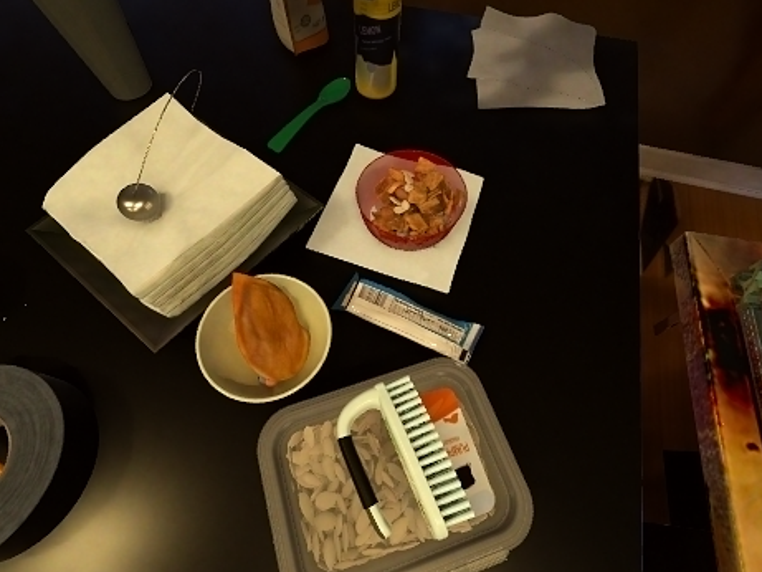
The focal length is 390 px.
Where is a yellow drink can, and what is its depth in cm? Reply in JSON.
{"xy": [379, 63], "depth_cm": 48.8}
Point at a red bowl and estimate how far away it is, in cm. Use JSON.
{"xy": [372, 177], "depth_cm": 45.1}
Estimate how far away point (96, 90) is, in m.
0.555
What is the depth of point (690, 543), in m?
0.557
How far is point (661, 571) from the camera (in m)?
0.593
